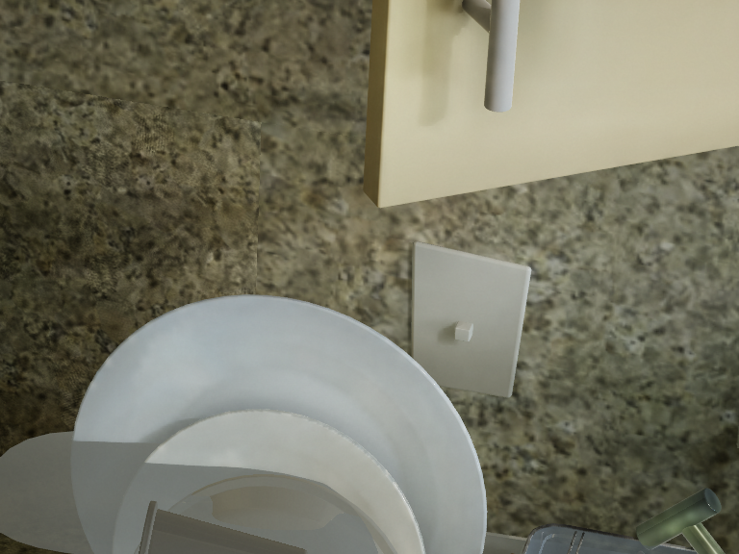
1. Along the viewing direction, how far away is the smaller white plate at <346, 464>, in feet?
approximately 5.8 ft
2. Does the translucent bowl at <288, 493> or pixel <478, 148> sit farther from the camera?
the translucent bowl at <288, 493>
3. How far apart, point to point, are pixel <95, 342> and the smaller white plate at <346, 464>, in feet?
approximately 1.0 ft
4. What's the z-distance of pixel <95, 342> from the camera, in feet?
approximately 6.6 ft
5. Depth estimate for pixel <632, 466>, please. Give it in feet.
approximately 6.4 ft
6. Estimate how far from the lens pixel <539, 272> is. Give it in feet.
approximately 6.2 ft
7. How far does the camera sit from pixel <395, 541>, in feet?
approximately 5.8 ft
8. What's the spatial distance between pixel <478, 148> and the translucent bowl at <288, 493>, in feet?
approximately 1.7 ft
